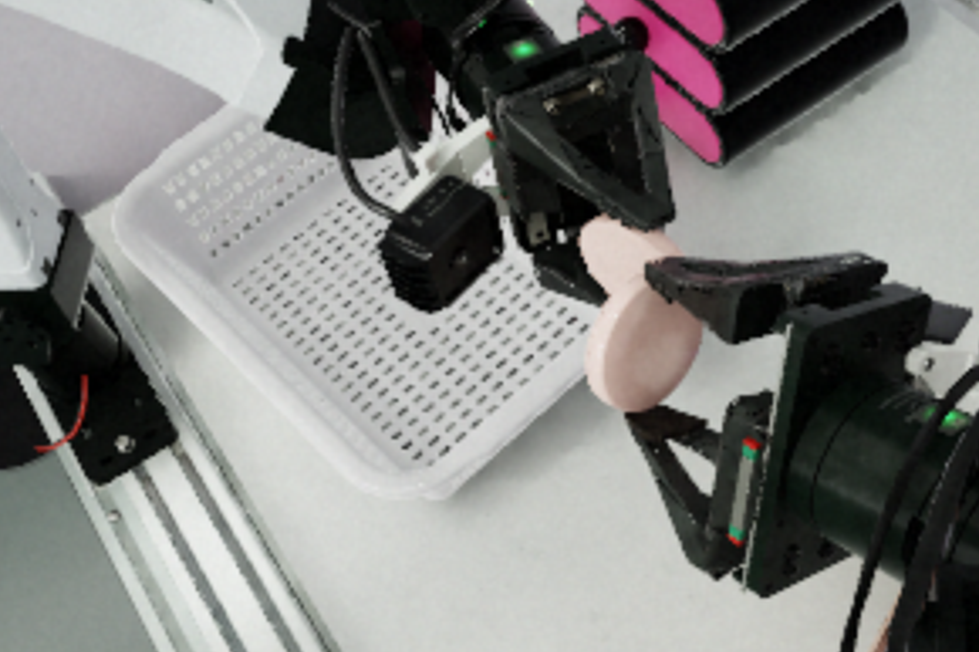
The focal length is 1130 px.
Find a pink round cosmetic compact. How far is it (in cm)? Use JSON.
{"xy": [629, 336], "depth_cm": 42.9}
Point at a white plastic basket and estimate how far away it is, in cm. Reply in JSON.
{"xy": [200, 302], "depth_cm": 77.0}
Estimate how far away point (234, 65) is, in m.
0.542
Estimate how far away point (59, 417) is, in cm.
82.4
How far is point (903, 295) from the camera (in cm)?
36.8
